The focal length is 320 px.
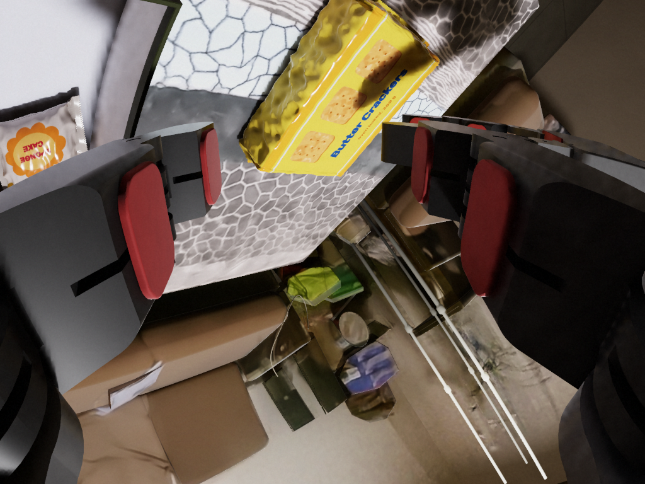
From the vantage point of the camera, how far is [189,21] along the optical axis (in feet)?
0.662

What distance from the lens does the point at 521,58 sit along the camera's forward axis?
52.91 inches

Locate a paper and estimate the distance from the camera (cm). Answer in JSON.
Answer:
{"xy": [123, 395], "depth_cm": 95.1}

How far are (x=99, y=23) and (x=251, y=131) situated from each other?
204mm

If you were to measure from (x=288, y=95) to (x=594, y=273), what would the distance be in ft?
1.005

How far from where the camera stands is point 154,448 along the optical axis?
3.515 ft

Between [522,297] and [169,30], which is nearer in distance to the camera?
[522,297]

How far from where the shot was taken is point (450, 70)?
0.446 meters

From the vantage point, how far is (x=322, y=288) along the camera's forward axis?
1.563 metres

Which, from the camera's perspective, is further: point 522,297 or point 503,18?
point 503,18

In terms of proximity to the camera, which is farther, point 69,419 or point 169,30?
point 169,30

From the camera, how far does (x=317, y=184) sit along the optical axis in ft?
1.800

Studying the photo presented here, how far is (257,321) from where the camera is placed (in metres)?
1.226

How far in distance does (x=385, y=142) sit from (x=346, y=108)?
0.064 metres

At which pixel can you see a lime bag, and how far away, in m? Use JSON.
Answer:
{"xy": [312, 278], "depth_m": 1.585}

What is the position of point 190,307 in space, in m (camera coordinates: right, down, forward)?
(-0.498, 0.246, 1.126)

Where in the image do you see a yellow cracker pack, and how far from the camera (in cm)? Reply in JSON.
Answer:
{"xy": [310, 112], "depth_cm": 29.6}

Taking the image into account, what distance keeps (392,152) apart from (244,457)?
5.614 ft

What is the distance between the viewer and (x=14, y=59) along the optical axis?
127 mm

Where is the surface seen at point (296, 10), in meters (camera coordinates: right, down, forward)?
(-0.024, -0.215, 0.244)
